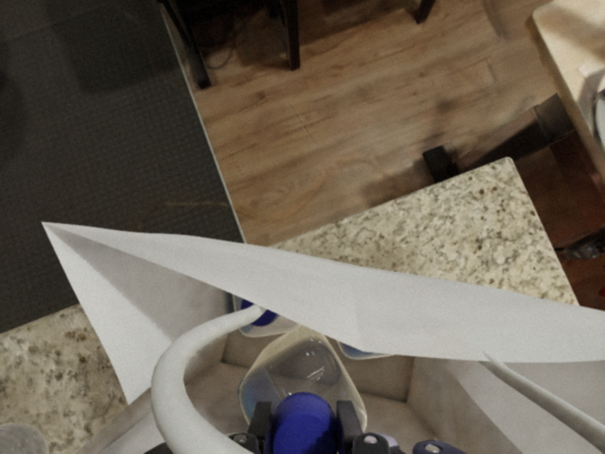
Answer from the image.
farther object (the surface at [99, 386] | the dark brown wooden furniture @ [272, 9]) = dark brown wooden furniture @ [272, 9]
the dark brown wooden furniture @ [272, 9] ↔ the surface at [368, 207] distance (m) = 0.85
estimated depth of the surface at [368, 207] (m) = 1.31
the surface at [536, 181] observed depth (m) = 1.31
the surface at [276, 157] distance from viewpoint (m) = 1.34
